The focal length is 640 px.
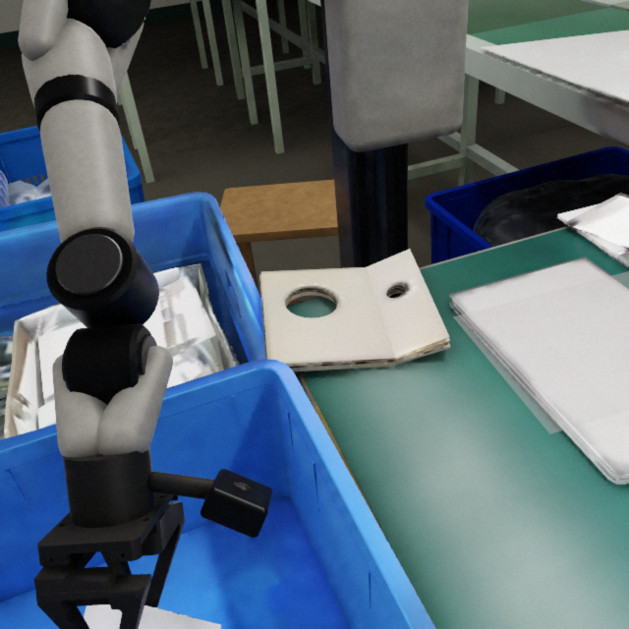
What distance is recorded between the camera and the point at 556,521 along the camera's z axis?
45.2cm

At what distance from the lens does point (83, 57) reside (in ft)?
1.68

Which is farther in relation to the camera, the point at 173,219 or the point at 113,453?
the point at 173,219

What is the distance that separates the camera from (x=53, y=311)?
863mm

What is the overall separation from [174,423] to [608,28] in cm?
135.7

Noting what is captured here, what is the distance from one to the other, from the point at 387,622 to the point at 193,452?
0.24m

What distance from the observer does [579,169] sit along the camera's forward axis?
1.72 meters

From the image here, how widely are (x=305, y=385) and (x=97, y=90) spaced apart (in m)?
0.30

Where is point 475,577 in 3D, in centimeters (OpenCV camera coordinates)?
(10.7, 17.5, 42.3)

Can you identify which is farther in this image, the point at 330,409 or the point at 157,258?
the point at 157,258

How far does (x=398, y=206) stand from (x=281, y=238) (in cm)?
43.1

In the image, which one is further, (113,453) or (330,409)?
(330,409)

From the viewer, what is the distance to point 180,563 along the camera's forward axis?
60.3 centimetres

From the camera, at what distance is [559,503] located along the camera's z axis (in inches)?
18.24

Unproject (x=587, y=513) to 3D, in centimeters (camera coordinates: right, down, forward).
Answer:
(19.4, 14.2, 45.5)

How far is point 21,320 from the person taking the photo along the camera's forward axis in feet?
2.77

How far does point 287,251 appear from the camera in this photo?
2.28 metres
